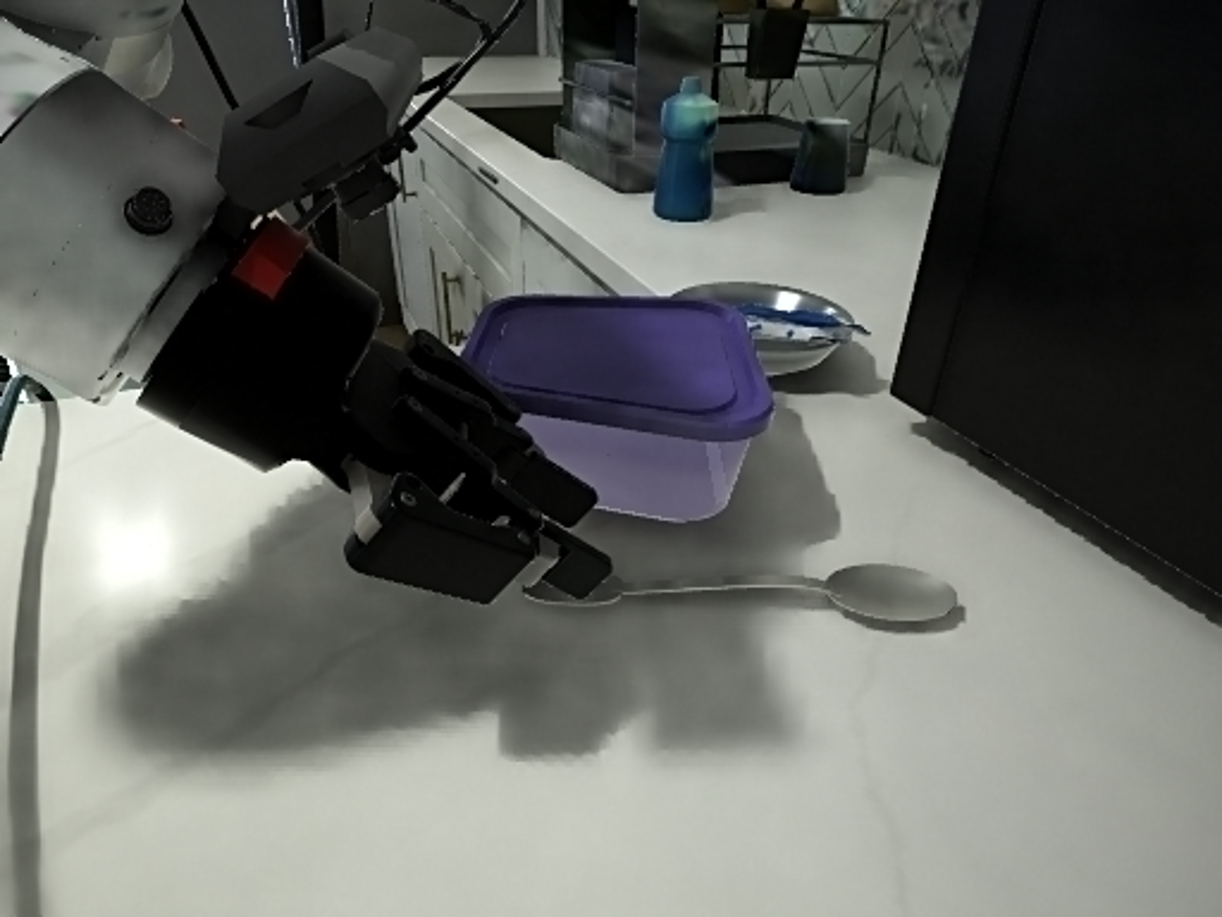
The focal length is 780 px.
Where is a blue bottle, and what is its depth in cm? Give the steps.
Position in the image: (693, 144)
Edges: (661, 147), (713, 150)
Span in the image = sqrt((713 - 661)^2 + (150 - 147)^2) = 52 px
Real span ≈ 5.8 cm
Distance from the camera = focal length * real span / span in the image = 780 * 5.8 / 52 = 87.0 cm
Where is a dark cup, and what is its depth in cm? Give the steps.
Position in the image: (826, 177)
Edges: (797, 154), (847, 158)
Span in the image = sqrt((847 - 797)^2 + (158 - 154)^2) = 50 px
Real span ≈ 6.3 cm
Distance from the camera = focal length * real span / span in the image = 780 * 6.3 / 50 = 98.3 cm
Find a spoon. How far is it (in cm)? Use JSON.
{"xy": [912, 598], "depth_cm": 35.1}
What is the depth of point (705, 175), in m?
0.875
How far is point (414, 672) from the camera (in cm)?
31.2
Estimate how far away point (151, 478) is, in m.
0.425
